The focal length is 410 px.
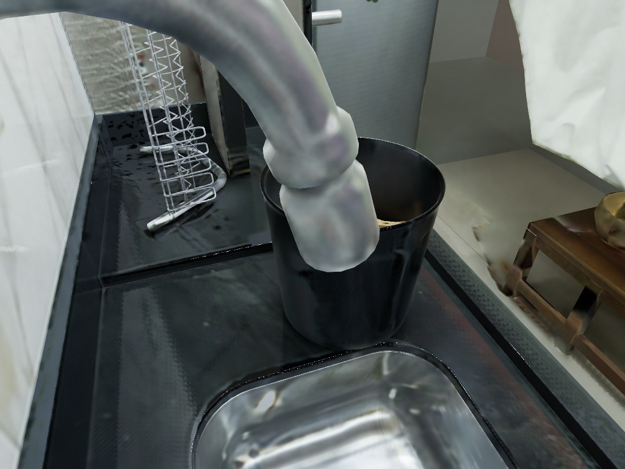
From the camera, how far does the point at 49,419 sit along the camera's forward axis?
14.99 inches

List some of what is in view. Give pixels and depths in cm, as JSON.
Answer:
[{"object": "wire dish rack", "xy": [190, 203], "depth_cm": 78.2}]

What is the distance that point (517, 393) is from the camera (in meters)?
0.51

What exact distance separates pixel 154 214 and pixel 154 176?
0.15 meters

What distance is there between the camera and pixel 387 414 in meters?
0.64

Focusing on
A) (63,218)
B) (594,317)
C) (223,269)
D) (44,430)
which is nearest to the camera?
(44,430)

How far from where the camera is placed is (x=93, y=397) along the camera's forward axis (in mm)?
503

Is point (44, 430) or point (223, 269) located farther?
point (223, 269)

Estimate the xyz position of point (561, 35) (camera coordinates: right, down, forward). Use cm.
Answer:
(77.4, -61.7, 128.5)

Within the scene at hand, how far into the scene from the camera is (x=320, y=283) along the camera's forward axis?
475 millimetres

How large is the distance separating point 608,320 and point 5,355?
6.653ft

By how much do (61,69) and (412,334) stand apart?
2.513 ft

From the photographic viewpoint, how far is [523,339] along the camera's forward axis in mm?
546

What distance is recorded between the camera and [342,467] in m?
0.59

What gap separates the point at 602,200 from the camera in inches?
59.82

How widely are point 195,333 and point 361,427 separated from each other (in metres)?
0.29

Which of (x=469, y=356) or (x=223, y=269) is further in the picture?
(x=223, y=269)

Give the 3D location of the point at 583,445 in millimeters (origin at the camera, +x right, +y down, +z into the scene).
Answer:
(298, 232, 455)
